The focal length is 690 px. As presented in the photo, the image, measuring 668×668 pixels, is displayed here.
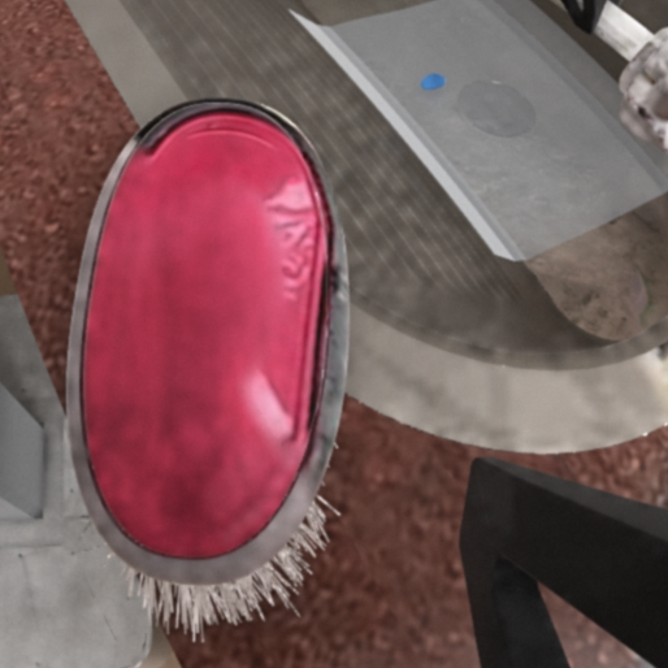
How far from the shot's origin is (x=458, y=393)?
19.0 centimetres

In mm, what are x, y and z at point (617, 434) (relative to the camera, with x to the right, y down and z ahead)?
(83, 28, 188)

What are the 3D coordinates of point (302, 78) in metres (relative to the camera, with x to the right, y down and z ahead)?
(-0.017, -0.158, 0.406)

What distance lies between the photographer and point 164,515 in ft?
0.448

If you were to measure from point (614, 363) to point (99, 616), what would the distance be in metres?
0.670

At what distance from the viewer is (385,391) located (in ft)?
0.617

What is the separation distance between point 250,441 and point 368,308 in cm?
6.9

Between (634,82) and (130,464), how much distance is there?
14.64 inches

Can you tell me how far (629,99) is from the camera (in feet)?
1.249

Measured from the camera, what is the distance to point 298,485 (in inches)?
5.69

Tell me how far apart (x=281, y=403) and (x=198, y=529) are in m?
0.033

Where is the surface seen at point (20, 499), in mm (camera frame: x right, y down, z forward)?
(-337, 176, 670)

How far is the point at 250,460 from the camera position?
0.142 m

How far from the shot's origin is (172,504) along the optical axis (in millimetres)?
137

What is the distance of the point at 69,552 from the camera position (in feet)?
2.345

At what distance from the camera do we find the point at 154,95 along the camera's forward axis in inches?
9.14
